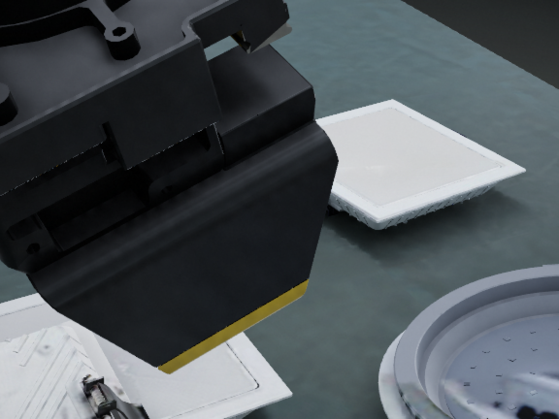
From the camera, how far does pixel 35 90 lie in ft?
0.59

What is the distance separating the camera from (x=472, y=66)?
1.09 meters

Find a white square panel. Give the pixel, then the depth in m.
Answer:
(411, 152), 0.833 m

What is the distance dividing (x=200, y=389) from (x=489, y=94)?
1.809 ft

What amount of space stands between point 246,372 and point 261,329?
103 mm

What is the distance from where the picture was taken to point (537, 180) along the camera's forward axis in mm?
880

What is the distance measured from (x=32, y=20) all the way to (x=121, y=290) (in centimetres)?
5.0

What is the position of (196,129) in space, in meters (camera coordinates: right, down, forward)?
(-0.014, -0.013, 0.187)

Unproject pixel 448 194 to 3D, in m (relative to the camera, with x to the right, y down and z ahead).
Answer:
(0.118, -0.010, 0.778)

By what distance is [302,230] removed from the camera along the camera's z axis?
21.9 centimetres

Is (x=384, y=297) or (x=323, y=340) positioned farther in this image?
(x=384, y=297)

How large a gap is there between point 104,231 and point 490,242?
0.62 meters

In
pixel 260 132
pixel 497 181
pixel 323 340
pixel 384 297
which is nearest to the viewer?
pixel 260 132

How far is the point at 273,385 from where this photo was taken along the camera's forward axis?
0.57 m

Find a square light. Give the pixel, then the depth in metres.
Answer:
(222, 409), 0.556 metres

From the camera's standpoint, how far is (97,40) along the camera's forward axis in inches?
7.36

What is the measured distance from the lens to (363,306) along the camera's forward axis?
27.97 inches

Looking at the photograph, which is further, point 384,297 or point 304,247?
point 384,297

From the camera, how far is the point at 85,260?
0.653ft
